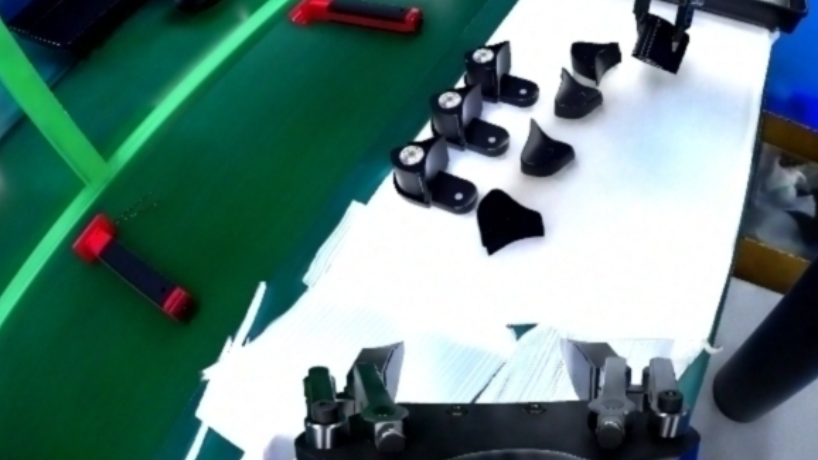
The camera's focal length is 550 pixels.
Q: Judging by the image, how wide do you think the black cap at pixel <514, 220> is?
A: 5.6 cm.
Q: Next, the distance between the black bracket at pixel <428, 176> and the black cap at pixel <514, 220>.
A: 10.7 cm.
